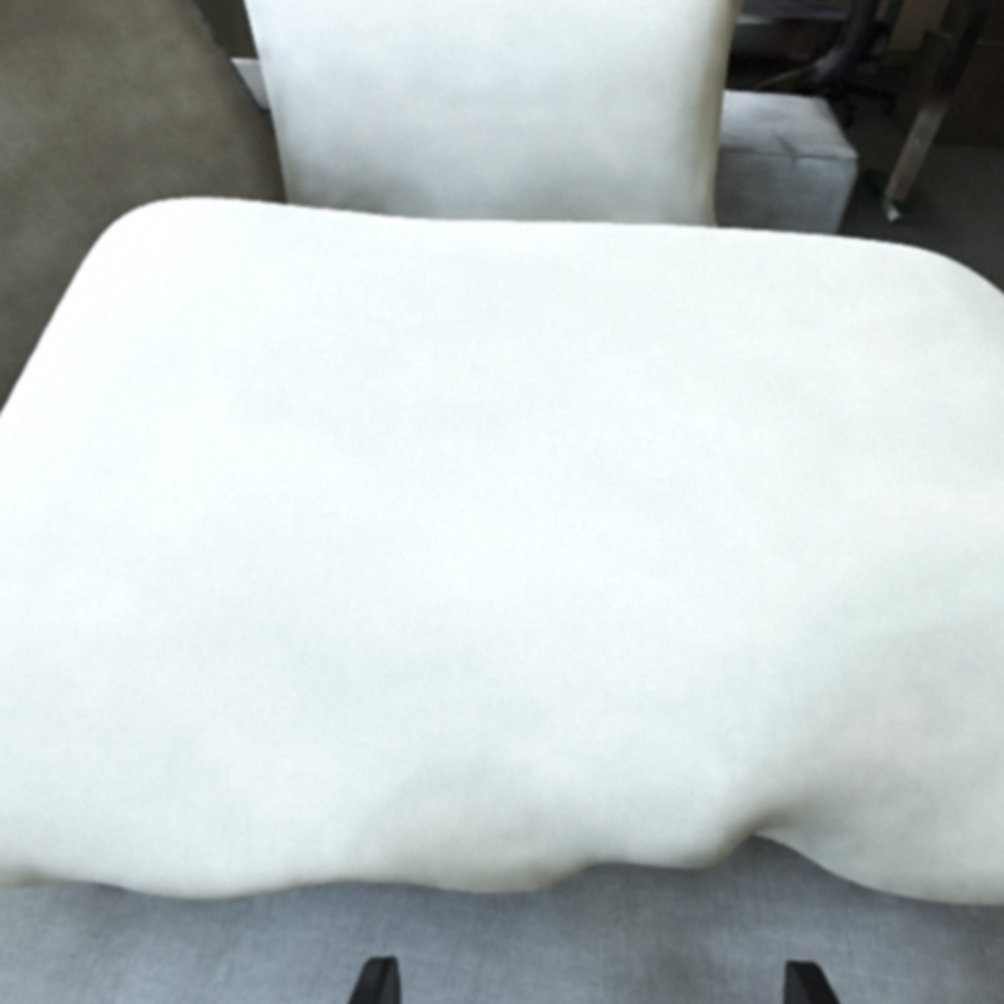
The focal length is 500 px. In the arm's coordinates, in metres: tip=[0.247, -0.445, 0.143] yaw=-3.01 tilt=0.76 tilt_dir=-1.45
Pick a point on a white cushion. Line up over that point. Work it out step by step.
White cushion: pixel (676, 465)
Going straight down, the gripper lands at: (584, 943)
Gap right in the picture ≈ 0.023 m
Gap up in the picture ≈ 0.099 m
Picture right, in the arm's axes = (cos(yaw), sin(yaw)) = (cos(-3.01), sin(-3.01)) = (-0.991, -0.131)
Picture up, in the arm's axes = (-sin(yaw), cos(yaw)) = (0.131, -0.991)
Move = gap right · picture right + gap up · picture up = 0.023 · (-0.991, -0.131) + 0.099 · (0.131, -0.991) = (-0.010, -0.101) m
New position = tip + move = (0.247, -0.445) + (-0.010, -0.101) = (0.237, -0.546) m
Distance to move = √((-0.010)² + (-0.101)²) = 0.101 m
Lined up already (within 0.02 m)? 0.101 ≥ 0.02, so no
